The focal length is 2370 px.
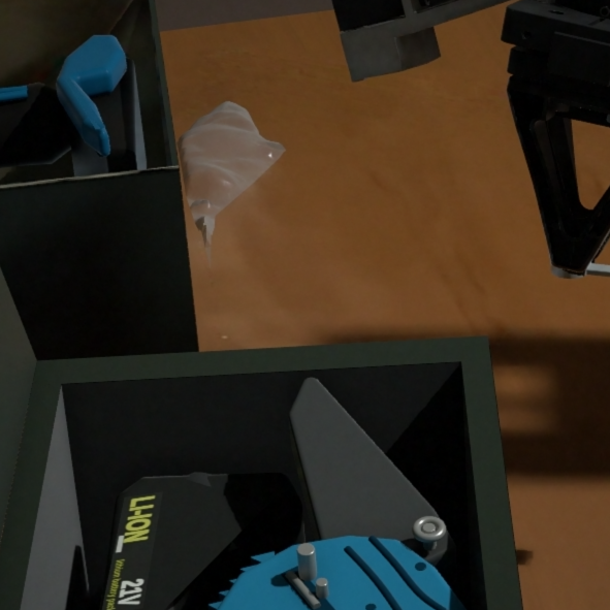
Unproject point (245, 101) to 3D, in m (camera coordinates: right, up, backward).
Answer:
(-0.035, 0.119, -1.384)

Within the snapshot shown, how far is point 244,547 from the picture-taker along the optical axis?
34.31 inches

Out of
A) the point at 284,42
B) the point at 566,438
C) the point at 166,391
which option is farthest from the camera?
the point at 284,42

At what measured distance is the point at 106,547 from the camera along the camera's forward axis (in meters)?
0.914

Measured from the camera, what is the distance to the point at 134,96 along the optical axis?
3.896 feet

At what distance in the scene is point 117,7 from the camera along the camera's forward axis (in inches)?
49.50

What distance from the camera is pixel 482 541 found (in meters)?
0.772

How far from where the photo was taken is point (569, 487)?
101.1 cm

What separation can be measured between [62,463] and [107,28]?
443 millimetres

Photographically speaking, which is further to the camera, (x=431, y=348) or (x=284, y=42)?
(x=284, y=42)

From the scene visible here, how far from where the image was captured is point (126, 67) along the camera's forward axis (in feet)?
3.948

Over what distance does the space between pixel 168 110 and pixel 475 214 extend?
20.8 cm

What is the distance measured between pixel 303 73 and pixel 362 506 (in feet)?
2.086

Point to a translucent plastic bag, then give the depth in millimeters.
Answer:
(227, 139), 1308 millimeters

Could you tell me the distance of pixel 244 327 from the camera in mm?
1150

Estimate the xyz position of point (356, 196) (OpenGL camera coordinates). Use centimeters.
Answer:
(2.8, 5.8, -126.6)

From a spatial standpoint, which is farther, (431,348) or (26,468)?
(431,348)

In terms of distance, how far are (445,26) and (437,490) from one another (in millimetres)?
614
